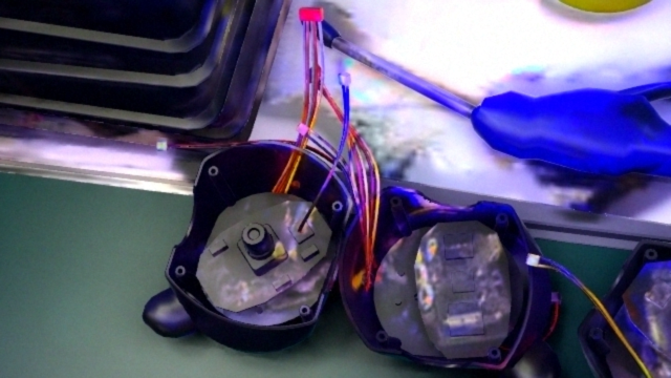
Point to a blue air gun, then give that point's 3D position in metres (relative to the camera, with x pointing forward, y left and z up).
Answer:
[537, 126], at (0.479, -0.095, 0.029)

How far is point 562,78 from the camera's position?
1.679 ft

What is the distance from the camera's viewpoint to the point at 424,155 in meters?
0.505

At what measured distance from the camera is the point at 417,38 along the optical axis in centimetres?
53.4

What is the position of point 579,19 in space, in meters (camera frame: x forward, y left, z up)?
(0.525, -0.125, 0.087)

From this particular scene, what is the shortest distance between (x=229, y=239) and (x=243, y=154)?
41mm

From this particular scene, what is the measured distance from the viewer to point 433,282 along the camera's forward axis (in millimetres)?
457

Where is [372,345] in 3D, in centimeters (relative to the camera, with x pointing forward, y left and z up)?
(43.1, -1.6, -6.6)

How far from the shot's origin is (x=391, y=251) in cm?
47.9

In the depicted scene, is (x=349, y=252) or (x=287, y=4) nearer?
(x=349, y=252)

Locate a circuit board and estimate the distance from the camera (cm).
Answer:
(468, 291), 45.2 cm

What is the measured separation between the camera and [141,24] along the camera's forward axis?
15.89 inches

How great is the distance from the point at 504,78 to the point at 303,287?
0.148 metres

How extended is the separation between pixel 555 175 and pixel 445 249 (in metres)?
0.071

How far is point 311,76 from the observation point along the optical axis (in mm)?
446

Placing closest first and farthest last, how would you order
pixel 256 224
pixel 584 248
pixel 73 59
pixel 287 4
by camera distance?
pixel 73 59 → pixel 256 224 → pixel 584 248 → pixel 287 4

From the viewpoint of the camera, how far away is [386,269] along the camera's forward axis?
1.559 ft

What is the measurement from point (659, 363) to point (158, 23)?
254 millimetres

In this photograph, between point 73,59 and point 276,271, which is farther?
point 276,271
